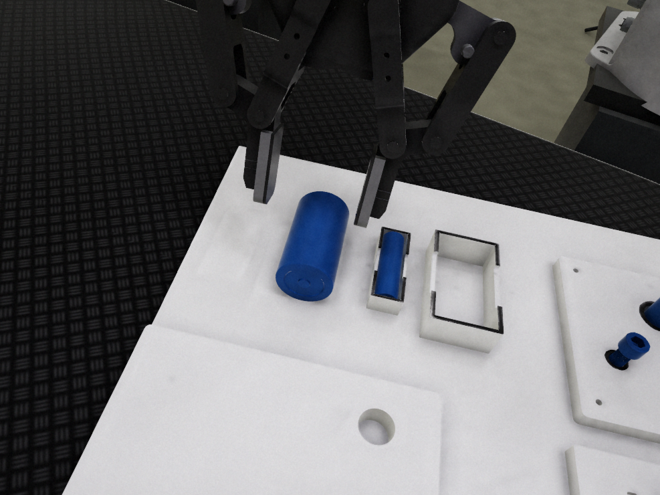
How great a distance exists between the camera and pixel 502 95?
1.964 metres

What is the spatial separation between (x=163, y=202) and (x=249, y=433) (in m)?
0.175

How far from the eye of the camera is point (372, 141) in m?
0.412

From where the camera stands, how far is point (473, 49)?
214 mm

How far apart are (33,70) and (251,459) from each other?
0.367 m

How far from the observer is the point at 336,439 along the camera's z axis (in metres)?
0.228

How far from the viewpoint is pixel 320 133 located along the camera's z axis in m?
0.410

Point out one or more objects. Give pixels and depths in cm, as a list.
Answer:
- large blue cylinder [319,214]: 29.4 cm
- small blue fastener [636,342]: 27.6 cm

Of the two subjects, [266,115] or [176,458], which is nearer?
[176,458]

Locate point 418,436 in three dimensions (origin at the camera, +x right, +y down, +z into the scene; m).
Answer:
(0.041, 0.087, 0.235)

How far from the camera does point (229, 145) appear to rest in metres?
0.384

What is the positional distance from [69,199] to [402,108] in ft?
0.736

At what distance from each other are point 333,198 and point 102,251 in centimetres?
14.1

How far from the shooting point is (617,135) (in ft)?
1.649

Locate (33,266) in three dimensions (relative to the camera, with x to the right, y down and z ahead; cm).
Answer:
(-17.0, 1.1, 28.9)

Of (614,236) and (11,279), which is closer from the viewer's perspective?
(11,279)

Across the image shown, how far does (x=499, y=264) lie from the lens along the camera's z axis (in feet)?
0.999

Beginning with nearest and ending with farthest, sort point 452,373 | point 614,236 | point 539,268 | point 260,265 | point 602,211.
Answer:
1. point 452,373
2. point 260,265
3. point 539,268
4. point 614,236
5. point 602,211
